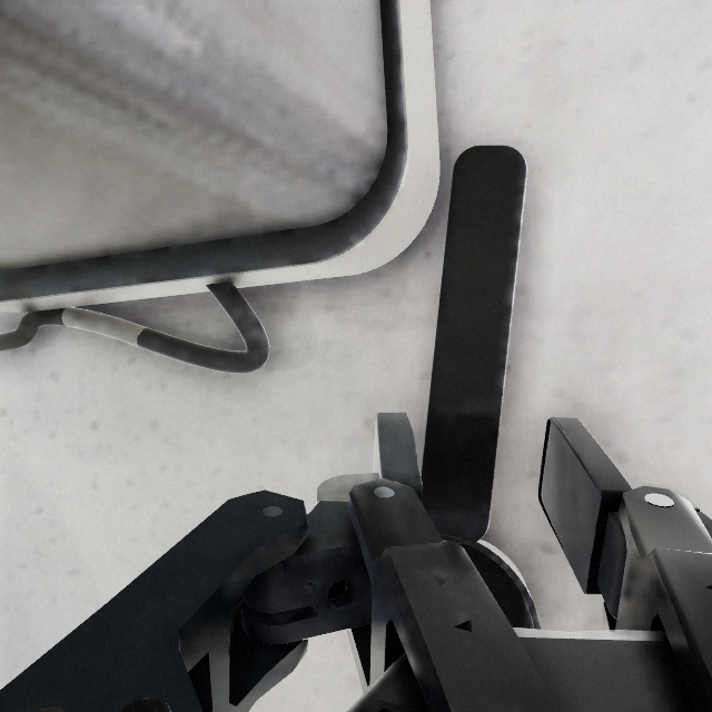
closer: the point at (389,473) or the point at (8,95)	the point at (8,95)
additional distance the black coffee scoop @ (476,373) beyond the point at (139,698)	92 millimeters
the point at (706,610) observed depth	88 millimeters
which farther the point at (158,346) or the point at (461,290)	the point at (158,346)
